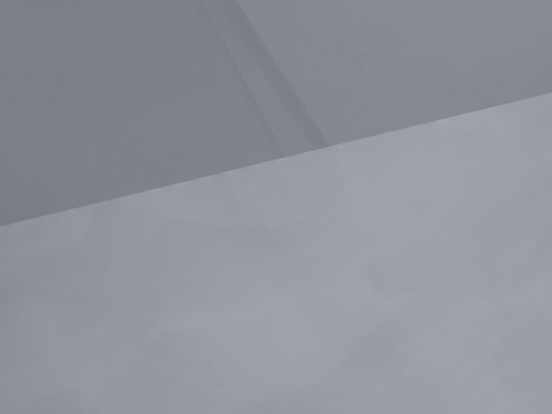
For this image, determine the depth of pixel (x=538, y=76).
a. 205mm
b. 290mm
c. 410mm
d. 146mm

b

What is the depth value of pixel (x=468, y=85)?
a. 290mm
b. 181mm

a

Find the depth of pixel (x=504, y=72).
a. 554mm
b. 1062mm
c. 289mm
d. 2036mm

c

depth from camera for pixel (x=222, y=412)
a. 135mm
b. 266mm

b

How far does pixel (x=468, y=85) sit from pixel (x=143, y=247)?
a. 27mm
b. 15mm
c. 47mm
d. 84mm

c

Would you say pixel (x=423, y=107) sits under 700mm away from the camera?
a. No
b. Yes

b

